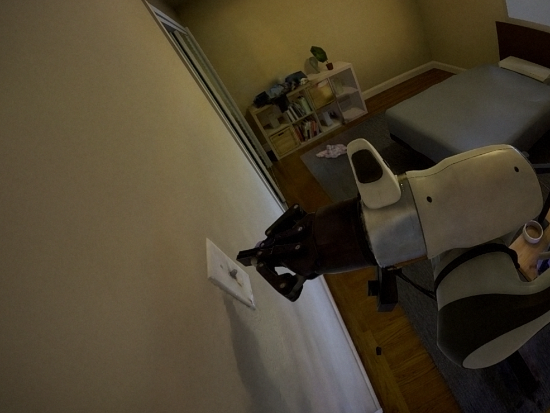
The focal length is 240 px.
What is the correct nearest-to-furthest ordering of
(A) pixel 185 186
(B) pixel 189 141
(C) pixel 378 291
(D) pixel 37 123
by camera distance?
(D) pixel 37 123 < (C) pixel 378 291 < (A) pixel 185 186 < (B) pixel 189 141

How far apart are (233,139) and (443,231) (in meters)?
1.194

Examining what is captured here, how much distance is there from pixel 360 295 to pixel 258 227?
115.6 centimetres

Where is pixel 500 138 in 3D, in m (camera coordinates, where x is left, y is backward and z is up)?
(-1.532, -1.106, 0.458)

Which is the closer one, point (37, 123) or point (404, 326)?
point (37, 123)

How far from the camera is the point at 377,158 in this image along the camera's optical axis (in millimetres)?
198

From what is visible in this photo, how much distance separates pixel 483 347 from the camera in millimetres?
121

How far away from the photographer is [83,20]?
9.48 inches

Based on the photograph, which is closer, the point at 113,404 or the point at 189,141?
the point at 113,404

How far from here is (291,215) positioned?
0.306 m

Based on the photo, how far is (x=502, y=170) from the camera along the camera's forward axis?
134mm

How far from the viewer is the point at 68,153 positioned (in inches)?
6.60

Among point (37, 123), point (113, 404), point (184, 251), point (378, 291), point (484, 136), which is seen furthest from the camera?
point (484, 136)

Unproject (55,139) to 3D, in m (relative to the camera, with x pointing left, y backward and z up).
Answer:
(0.202, -0.154, 0.060)

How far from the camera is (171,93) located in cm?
57.8

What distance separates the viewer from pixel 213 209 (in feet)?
1.542

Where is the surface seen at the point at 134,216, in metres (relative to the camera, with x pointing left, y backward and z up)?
(0.152, -0.233, -0.011)

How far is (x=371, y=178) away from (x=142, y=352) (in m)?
0.240

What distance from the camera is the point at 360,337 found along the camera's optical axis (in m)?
1.335

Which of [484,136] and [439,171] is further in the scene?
[484,136]

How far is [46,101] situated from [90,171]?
0.298 feet

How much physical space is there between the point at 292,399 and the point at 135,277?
0.314 meters

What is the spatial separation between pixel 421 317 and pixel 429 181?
1480mm
